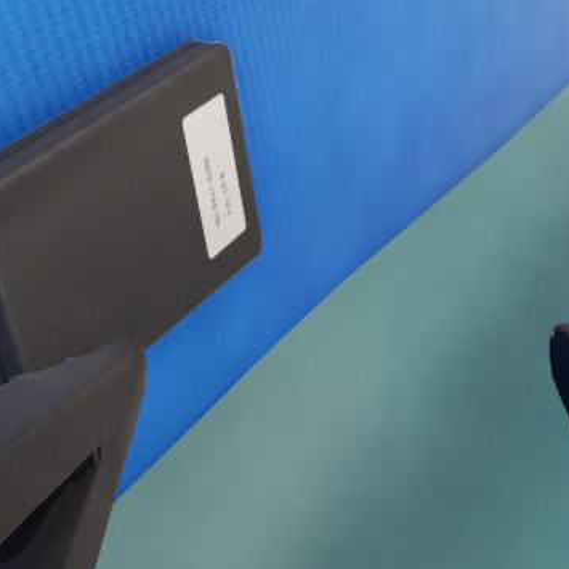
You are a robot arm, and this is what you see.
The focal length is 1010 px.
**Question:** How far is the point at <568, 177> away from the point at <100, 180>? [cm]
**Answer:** That's roughly 36.1 centimeters.

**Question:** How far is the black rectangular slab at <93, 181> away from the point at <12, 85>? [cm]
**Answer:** That's roughly 2.9 centimeters.

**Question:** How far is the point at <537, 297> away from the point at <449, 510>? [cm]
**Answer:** That's roughly 14.3 centimeters.

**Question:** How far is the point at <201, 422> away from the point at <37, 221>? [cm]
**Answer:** That's roughly 11.3 centimeters.

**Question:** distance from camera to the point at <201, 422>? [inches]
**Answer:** The depth is 12.7 inches.

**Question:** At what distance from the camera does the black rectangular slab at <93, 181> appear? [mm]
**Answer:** 244 millimeters, roughly.

